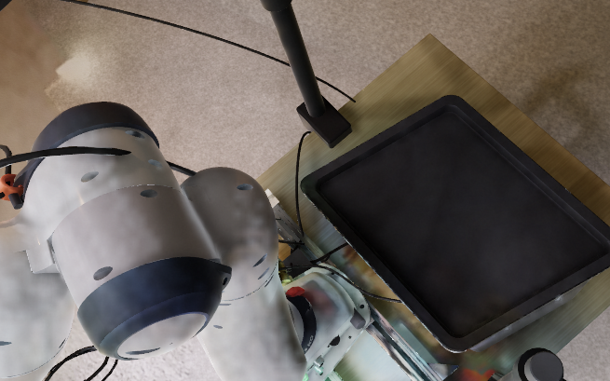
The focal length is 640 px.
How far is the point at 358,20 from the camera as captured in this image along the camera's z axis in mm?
2196

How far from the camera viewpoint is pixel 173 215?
48.2 cm

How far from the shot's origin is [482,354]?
1100mm

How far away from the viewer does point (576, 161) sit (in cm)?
118.2

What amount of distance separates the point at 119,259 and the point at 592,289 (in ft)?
2.999

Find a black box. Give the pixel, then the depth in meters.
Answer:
(451, 246), 0.972 meters

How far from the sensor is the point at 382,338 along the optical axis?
43.48 inches

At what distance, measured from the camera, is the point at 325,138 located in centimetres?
126.4

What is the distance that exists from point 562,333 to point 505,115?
42.0 cm

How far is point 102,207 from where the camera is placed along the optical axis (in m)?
0.463

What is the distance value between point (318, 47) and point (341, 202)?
1.267 m

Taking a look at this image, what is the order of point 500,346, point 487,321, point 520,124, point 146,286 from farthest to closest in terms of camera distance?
point 520,124 → point 500,346 → point 487,321 → point 146,286

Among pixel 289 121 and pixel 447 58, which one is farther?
pixel 289 121

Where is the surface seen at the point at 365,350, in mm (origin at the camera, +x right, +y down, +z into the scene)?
(108, 287, 1140)

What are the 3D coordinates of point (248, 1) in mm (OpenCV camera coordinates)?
(-206, -684, 2307)

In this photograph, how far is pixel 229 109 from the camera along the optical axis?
2169mm

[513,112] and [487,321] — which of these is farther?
[513,112]

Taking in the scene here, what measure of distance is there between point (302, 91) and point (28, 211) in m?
0.744
